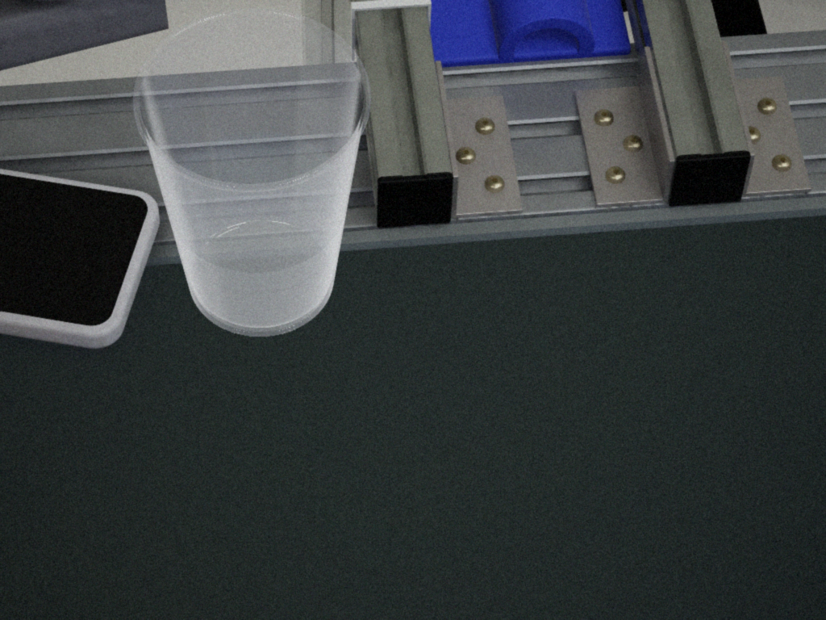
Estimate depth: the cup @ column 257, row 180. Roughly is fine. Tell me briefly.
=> Roughly 90 cm.
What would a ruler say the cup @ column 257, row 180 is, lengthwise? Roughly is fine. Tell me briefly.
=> Roughly 13 cm.
